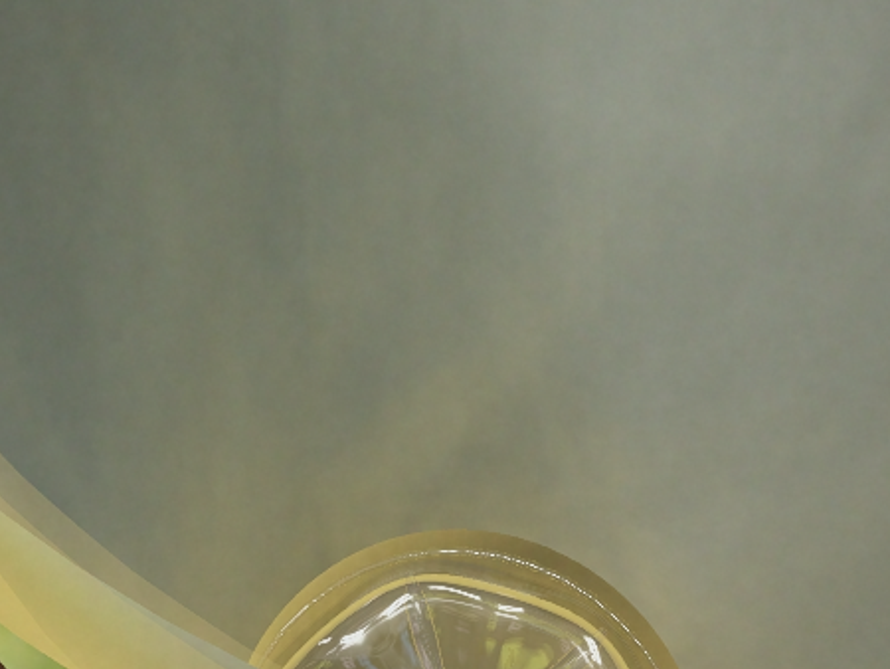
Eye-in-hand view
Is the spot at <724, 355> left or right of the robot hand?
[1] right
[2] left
[1] right

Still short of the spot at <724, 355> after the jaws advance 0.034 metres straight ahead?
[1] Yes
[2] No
[2] No

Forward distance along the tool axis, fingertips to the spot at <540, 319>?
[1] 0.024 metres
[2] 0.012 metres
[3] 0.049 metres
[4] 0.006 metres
[1] 0.024 metres

